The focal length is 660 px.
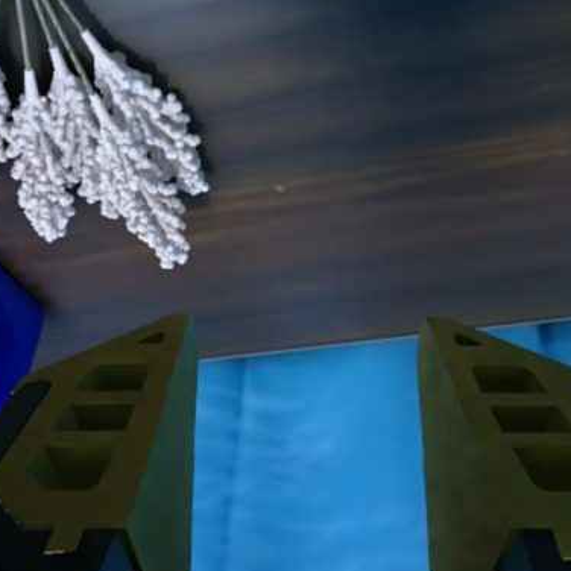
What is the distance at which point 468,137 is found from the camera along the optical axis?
0.938 feet

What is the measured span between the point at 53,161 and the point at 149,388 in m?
0.18

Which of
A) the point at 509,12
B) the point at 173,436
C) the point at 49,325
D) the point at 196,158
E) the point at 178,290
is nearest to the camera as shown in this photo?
the point at 173,436

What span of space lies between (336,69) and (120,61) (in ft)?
0.27

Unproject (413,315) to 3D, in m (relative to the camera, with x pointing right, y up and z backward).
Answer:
(0.079, -0.018, -0.407)

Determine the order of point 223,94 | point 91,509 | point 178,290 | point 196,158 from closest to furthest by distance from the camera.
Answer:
point 91,509 < point 223,94 < point 196,158 < point 178,290

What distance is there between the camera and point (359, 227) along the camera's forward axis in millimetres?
337

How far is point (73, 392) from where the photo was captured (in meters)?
0.11

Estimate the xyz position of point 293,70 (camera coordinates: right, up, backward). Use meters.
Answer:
(0.003, 0.085, -0.257)

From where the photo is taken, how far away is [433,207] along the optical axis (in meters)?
0.32

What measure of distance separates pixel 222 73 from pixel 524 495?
214mm

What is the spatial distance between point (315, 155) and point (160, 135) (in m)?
0.07

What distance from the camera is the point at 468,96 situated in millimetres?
267

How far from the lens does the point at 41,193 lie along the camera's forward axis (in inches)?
10.98

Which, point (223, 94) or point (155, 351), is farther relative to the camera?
point (223, 94)

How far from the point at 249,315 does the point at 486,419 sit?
313mm

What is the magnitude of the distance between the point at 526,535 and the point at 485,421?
0.075ft

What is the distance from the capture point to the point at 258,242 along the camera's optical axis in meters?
0.35

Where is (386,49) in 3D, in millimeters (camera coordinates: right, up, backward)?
(39, 91, -249)

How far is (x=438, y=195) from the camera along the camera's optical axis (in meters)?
0.32

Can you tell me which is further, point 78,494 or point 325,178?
point 325,178

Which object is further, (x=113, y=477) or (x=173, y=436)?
(x=173, y=436)

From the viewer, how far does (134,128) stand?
25.6 centimetres
